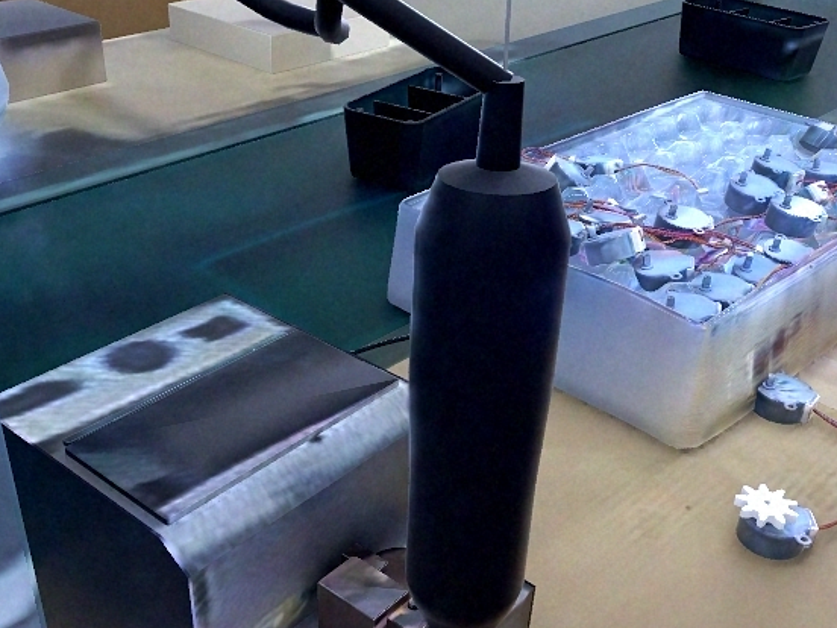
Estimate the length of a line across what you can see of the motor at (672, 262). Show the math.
Real size ~ 4.1 cm
Endpoints: (635, 273), (693, 257)
Size in pixels = sqrt((693 - 635)**2 + (273 - 257)**2) = 60 px
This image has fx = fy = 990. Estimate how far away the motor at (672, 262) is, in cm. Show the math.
Depth = focal length * real size / size in pixels = 990 * 4.1 / 60 = 67.6 cm
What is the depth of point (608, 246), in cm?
66.6
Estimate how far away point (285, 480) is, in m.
0.363
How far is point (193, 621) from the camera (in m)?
0.339
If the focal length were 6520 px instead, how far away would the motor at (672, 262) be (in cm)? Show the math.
Depth = focal length * real size / size in pixels = 6520 * 4.1 / 60 = 445.5 cm
